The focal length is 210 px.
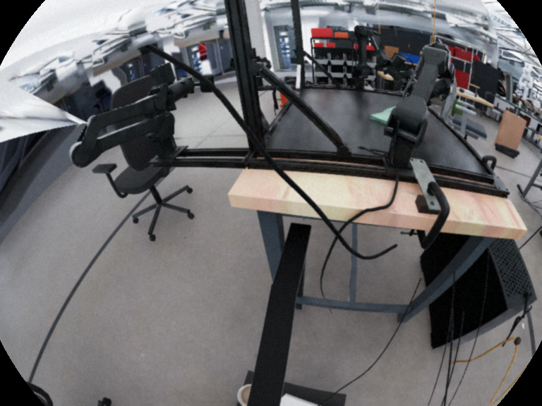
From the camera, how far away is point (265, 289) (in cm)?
111.0

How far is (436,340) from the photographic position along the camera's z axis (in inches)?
25.45

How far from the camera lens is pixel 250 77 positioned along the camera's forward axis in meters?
0.402

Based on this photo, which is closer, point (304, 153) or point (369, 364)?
point (304, 153)

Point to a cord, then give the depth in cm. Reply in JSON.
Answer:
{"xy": [260, 150], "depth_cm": 22.3}

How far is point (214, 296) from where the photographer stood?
1.098m

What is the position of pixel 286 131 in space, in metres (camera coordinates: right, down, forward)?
(0.051, -0.230, 0.646)

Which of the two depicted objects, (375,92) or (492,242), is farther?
(375,92)

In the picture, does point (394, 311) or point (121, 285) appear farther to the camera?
point (121, 285)

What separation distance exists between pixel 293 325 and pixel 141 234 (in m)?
1.396

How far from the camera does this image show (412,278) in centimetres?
100.5

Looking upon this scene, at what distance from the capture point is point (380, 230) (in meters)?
1.310

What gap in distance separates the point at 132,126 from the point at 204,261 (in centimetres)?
103.2

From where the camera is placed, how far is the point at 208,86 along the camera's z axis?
189mm

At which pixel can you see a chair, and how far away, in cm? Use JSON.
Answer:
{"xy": [467, 128], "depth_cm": 154.1}

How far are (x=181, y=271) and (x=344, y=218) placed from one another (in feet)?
3.915

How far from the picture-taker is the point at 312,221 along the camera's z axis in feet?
4.766

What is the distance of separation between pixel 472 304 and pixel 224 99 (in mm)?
1038

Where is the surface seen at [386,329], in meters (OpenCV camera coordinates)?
(0.593, 0.652, 0.826)
